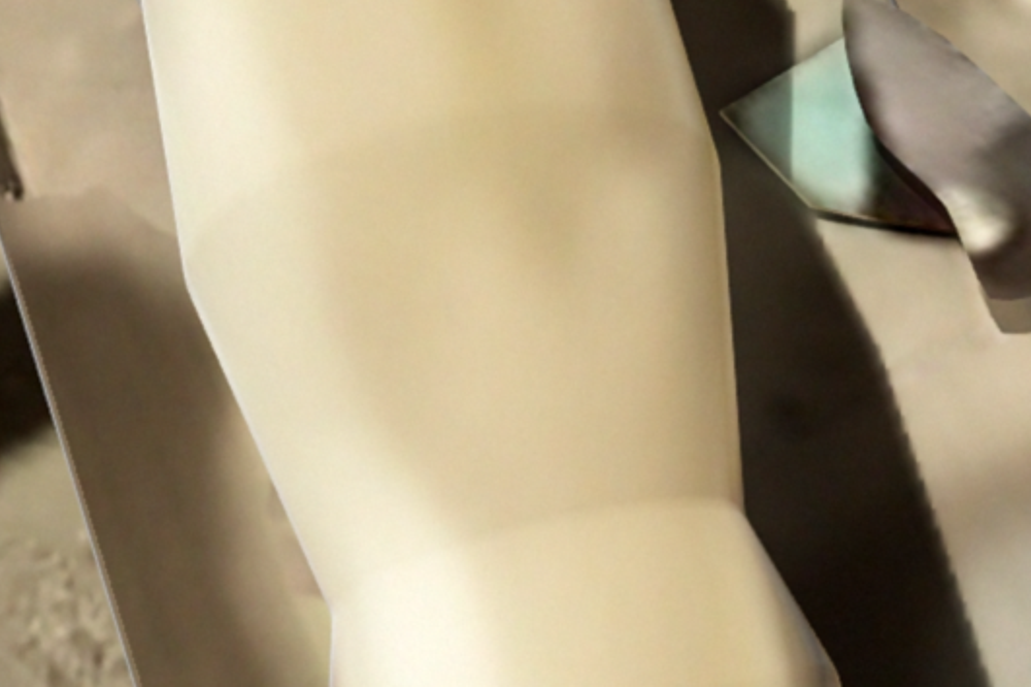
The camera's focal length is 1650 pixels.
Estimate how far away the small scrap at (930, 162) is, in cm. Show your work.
Actual size ≈ 2.2 cm
Edge pixels: (876, 221), (1001, 87)
Size in pixels = √((1001 - 876)² + (221 - 87)²) = 183 px
Distance = focal length × actual size / size in pixels = 1650 × 2.2 / 183 = 19.8 cm
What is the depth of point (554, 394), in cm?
9.6
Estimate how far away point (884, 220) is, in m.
0.204
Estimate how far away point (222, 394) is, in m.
0.383
